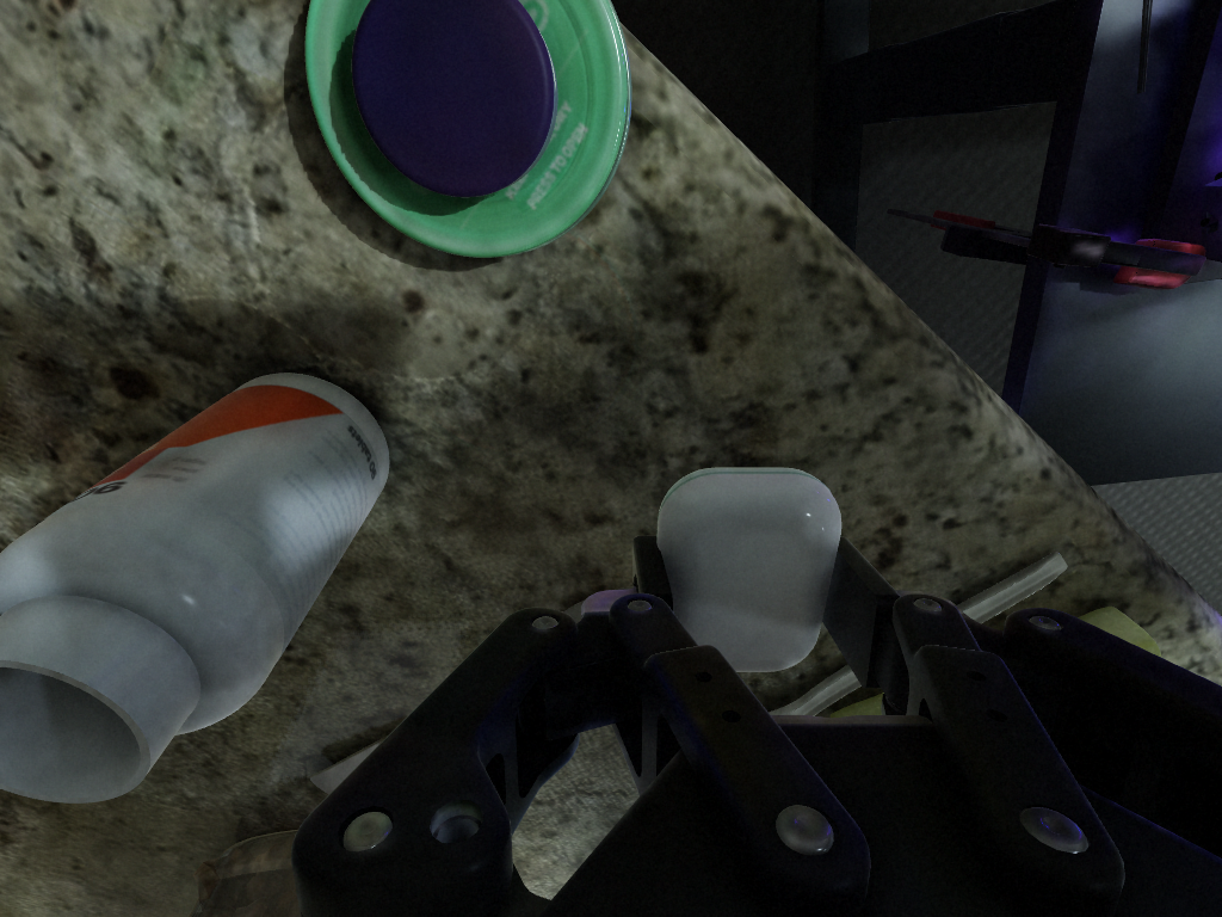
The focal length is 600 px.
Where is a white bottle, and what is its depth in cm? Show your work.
Location: (180, 614)
Endpoints: (96, 483), (256, 693)
Span in pixels = √((256 − 96)² + (693 − 483)²) = 264 px
Actual span ≈ 5.0 cm
Distance = focal length × actual span ÷ span in pixels = 600 × 5.0 ÷ 264 = 11.4 cm
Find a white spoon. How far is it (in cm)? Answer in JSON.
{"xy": [988, 603], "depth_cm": 21.8}
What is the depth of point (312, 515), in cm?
13.7
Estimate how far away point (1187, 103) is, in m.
0.34
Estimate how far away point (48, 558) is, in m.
0.10
